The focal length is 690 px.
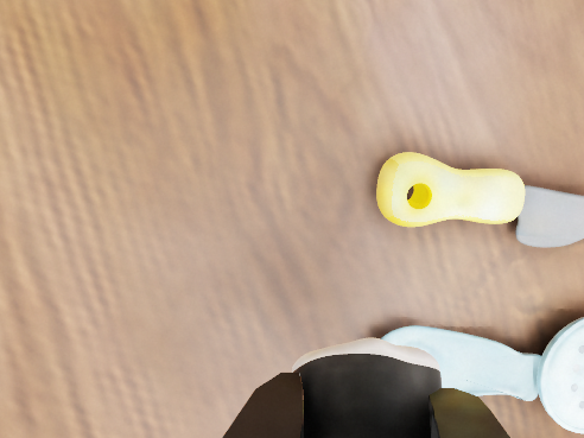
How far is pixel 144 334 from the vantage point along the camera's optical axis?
227 mm

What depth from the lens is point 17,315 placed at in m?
0.224

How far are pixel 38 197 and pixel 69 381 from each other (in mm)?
60

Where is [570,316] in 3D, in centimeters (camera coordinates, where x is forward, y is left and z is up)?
(23.4, -9.8, -3.4)

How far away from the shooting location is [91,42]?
0.711ft

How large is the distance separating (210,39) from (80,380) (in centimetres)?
11.7

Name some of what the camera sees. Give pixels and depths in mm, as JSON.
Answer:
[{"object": "yellow knife", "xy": [556, 227], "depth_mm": 221}]

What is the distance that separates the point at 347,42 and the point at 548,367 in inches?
4.90

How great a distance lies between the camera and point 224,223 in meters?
0.224

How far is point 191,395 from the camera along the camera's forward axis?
0.230m

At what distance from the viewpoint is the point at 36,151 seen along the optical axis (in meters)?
0.219

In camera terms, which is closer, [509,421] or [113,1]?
[113,1]

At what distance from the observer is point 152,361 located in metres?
0.228

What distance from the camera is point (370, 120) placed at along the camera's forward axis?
223 millimetres

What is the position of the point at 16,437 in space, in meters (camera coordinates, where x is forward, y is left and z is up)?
(0.229, 0.090, -0.072)

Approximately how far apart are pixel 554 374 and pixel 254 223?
11.1 cm
